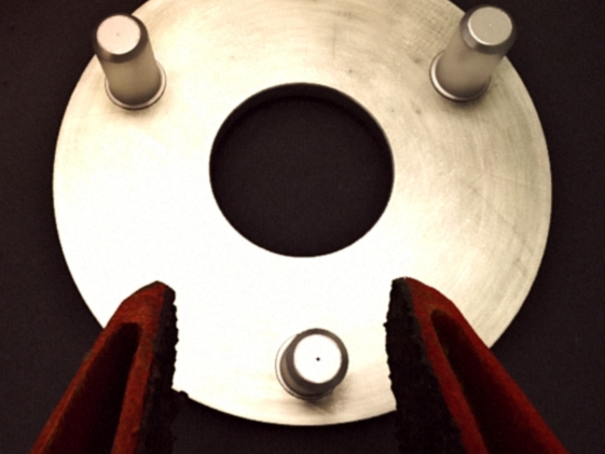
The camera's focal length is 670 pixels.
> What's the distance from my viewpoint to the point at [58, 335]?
176mm or so.
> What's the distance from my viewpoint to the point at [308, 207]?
190mm or so.
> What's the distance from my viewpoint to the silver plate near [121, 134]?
183mm or so.
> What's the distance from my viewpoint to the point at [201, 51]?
192mm or so.
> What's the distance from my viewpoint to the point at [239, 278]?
175mm or so.
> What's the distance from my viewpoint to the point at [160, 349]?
87mm or so.
